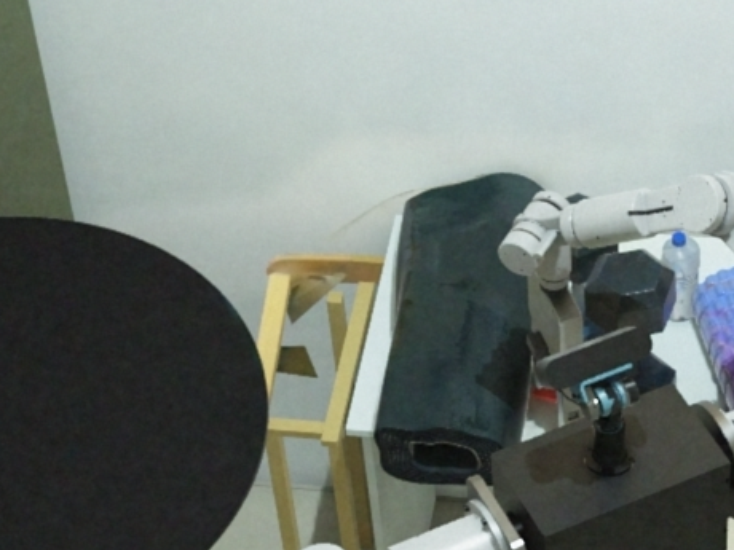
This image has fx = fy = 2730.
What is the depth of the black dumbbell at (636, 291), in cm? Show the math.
True size ~ 15.0 cm
Edge pixels: (584, 291), (676, 291)
Apparent size = 676 - 584 = 92 px
Distance = focal length * true size / apparent size = 2730 * 15.0 / 92 = 445.1 cm
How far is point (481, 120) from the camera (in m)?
4.68
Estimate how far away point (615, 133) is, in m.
4.67
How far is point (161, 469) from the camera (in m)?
4.49
